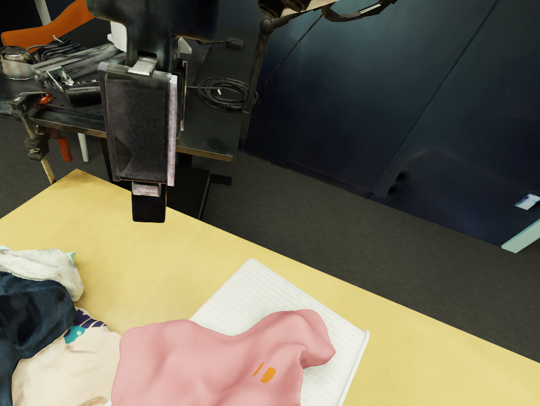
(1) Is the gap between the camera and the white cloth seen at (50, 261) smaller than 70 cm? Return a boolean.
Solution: True
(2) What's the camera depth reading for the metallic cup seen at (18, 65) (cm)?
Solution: 64.4 cm.
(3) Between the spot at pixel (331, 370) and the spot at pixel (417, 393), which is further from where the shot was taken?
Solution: The spot at pixel (417, 393).
